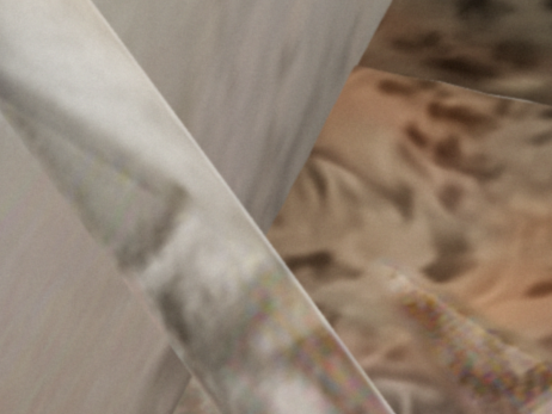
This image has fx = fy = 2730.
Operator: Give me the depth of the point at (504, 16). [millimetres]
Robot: 845
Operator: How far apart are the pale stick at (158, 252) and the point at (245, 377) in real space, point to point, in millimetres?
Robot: 25
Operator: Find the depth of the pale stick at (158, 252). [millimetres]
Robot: 445
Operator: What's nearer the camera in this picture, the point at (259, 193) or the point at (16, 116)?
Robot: point at (16, 116)
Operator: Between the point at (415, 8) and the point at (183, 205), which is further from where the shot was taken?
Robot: point at (415, 8)
